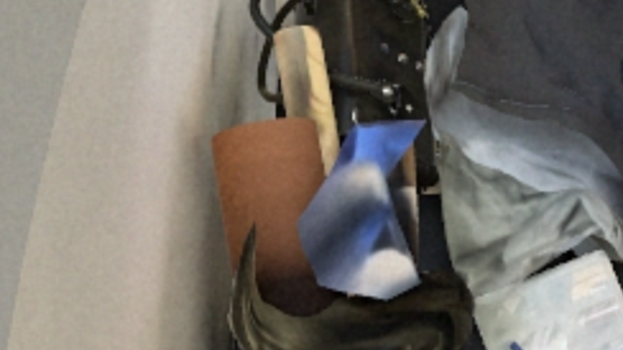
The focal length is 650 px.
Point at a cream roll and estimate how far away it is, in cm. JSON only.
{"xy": [292, 52], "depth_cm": 63.6}
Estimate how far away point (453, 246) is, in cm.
74.2
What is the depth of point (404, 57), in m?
0.748
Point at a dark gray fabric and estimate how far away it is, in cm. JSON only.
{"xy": [534, 37], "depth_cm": 82.6}
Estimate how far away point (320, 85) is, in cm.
63.5
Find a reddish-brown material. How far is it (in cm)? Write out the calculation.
Pixel: (292, 169)
Edges: (260, 120), (294, 316)
Size in the image = √((294 - 260)² + (316 - 120)²) = 199 px
Real size ≈ 18.4 cm
Distance from the camera = focal length · real size / size in the image = 650 · 18.4 / 199 = 60.1 cm
